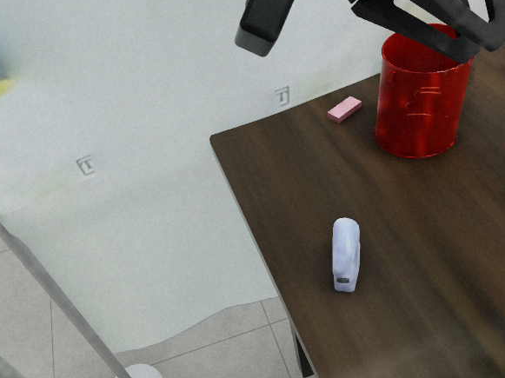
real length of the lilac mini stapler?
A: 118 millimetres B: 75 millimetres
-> B: 75 millimetres
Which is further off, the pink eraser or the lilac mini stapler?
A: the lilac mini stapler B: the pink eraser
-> B: the pink eraser
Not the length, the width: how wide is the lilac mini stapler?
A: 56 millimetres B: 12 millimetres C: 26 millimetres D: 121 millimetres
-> C: 26 millimetres
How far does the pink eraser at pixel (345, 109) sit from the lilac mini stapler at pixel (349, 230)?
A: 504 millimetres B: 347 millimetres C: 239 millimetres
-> C: 239 millimetres
